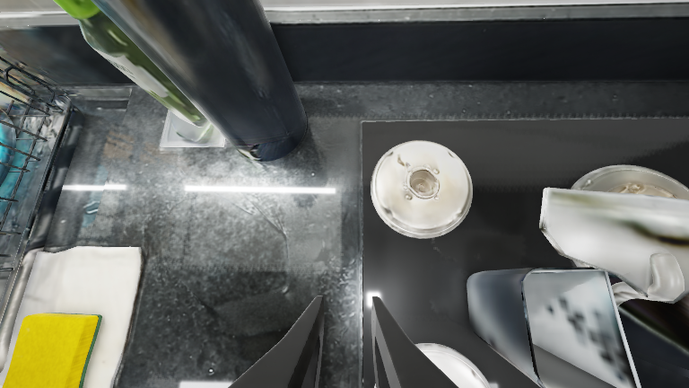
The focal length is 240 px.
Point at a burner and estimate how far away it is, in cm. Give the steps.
Location: (421, 187)
Endpoints: (370, 189), (472, 189)
Size in the image = 472 - 370 = 102 px
True size: about 13.1 cm
Distance from the camera = focal length * true size / size in the image = 240 * 13.1 / 102 = 30.8 cm
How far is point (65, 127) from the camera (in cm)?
35.5
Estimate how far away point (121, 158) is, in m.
0.35
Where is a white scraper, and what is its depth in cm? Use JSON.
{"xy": [658, 231], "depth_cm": 16.7}
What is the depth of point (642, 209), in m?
0.17
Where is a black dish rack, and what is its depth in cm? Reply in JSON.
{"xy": [18, 181], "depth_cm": 32.0}
